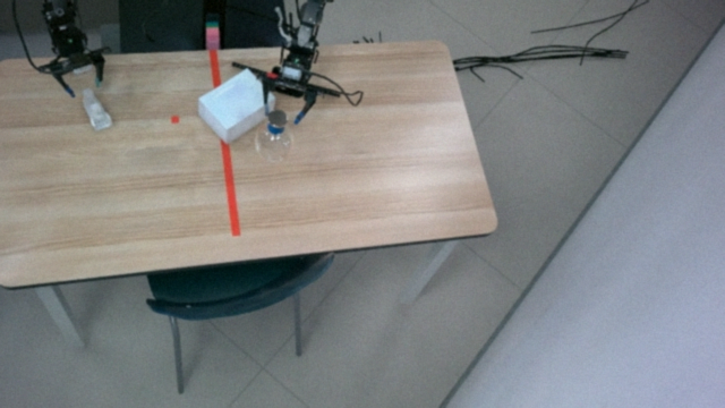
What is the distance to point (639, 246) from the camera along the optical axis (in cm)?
149.6

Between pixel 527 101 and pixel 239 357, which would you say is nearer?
pixel 239 357

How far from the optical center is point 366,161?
77.72 inches

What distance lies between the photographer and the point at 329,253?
1865mm

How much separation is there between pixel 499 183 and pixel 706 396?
2177 millimetres

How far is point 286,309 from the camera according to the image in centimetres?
251.3

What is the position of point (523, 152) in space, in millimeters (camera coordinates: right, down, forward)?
(622, -199, 2948)

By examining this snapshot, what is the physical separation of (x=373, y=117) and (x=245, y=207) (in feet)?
1.420

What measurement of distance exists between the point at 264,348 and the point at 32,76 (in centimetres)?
107.7

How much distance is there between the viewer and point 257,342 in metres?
2.450

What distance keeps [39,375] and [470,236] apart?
136.1 cm

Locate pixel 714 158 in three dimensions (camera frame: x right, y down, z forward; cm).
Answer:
(67.4, -8.8, 146.5)

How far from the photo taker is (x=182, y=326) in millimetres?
2429

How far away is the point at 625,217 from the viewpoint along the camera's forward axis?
191.2cm

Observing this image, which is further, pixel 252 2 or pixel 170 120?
pixel 252 2

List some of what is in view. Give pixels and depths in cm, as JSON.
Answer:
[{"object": "clear glass container", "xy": [276, 146], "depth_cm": 185.3}, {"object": "white box", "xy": [245, 104], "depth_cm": 189.1}, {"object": "white plastic holder", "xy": [88, 101], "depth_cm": 187.8}]

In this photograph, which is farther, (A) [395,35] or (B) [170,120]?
(A) [395,35]

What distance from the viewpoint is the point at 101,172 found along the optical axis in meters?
1.830
